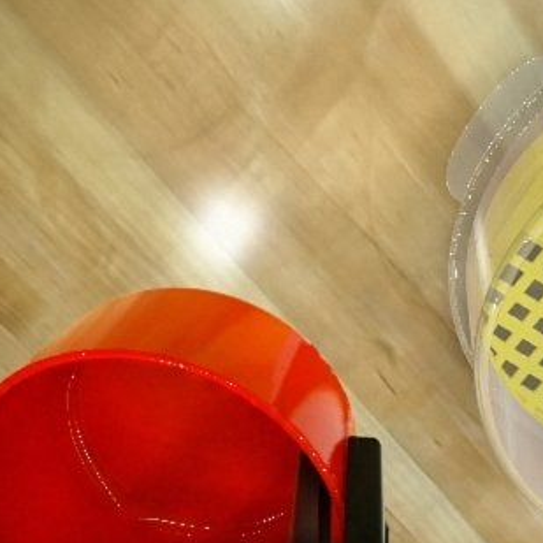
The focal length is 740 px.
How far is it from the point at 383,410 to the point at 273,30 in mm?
154

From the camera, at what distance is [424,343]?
28.6 centimetres

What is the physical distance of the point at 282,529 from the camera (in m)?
0.167

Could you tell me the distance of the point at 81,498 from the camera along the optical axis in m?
0.168

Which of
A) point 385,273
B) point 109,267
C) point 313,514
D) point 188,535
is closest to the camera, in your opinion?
point 313,514

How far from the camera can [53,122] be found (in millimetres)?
282

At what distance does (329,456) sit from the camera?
123mm

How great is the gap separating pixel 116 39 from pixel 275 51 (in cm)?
5.5

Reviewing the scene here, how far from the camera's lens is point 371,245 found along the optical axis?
0.274 meters

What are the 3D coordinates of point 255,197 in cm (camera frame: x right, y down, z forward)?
(-0.5, -2.7, 27.6)

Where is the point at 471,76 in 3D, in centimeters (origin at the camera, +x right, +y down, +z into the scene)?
(6.5, -6.3, 24.1)

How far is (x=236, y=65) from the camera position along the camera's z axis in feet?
0.845

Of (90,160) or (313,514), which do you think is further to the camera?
(90,160)

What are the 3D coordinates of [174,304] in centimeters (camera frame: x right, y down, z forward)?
(-1.7, 0.6, 13.7)

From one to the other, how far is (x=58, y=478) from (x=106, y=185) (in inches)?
5.77

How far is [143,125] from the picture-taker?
275 millimetres

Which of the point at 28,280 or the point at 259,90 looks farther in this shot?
the point at 28,280

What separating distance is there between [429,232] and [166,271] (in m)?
0.105

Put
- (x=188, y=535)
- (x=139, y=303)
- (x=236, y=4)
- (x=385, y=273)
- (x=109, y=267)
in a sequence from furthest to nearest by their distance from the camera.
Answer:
(x=109, y=267) > (x=385, y=273) > (x=236, y=4) > (x=188, y=535) > (x=139, y=303)

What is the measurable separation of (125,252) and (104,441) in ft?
0.456

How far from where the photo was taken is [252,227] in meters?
0.282

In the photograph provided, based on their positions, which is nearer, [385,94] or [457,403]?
[385,94]
